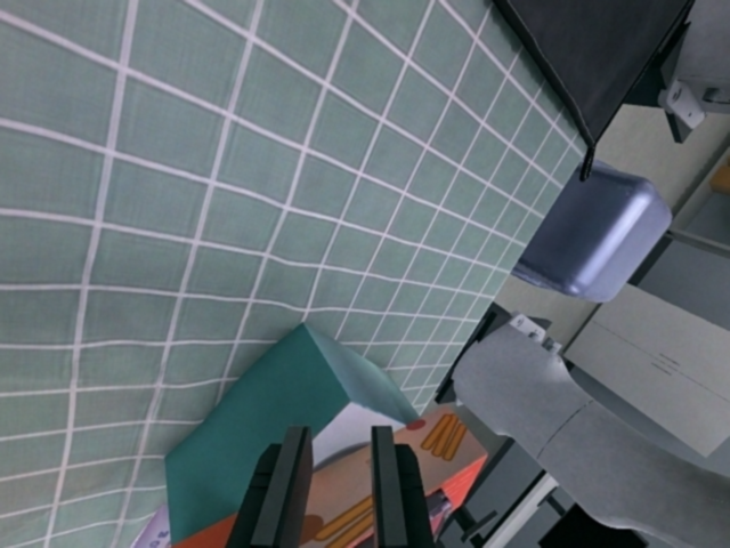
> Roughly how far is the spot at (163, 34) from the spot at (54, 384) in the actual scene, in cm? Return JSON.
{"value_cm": 21.0}
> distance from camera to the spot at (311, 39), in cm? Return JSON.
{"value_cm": 17.8}
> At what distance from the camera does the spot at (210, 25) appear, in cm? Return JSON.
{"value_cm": 15.3}
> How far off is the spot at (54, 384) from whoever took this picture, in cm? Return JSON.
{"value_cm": 20.0}
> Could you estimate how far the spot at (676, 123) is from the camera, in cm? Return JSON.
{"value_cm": 44.2}
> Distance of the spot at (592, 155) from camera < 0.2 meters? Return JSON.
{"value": false}
